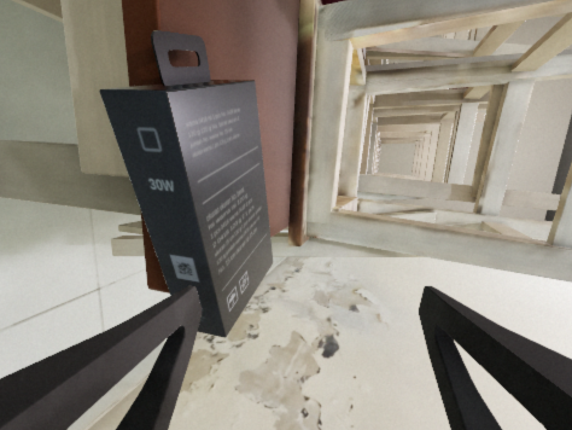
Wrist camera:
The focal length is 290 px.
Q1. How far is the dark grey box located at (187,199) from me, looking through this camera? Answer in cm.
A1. around 15.5 centimetres

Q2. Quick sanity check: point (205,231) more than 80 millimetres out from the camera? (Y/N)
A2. Y

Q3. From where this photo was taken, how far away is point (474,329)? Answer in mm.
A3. around 70 millimetres

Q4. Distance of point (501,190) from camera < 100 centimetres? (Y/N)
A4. Y

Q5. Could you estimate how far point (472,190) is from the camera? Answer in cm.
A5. around 63.1 centimetres

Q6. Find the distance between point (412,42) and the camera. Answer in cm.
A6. around 87.4 centimetres

